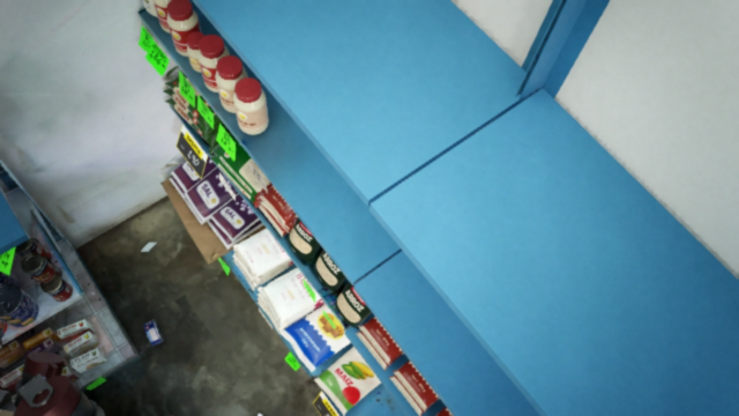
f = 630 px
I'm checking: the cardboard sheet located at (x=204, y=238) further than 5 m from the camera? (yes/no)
No.
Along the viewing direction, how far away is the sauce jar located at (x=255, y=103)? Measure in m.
Approximately 1.44 m.
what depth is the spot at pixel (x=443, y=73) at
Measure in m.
Approximately 1.15 m.
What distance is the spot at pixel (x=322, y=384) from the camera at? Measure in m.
Approximately 2.08 m.
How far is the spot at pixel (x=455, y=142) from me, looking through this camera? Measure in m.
Approximately 1.08 m.
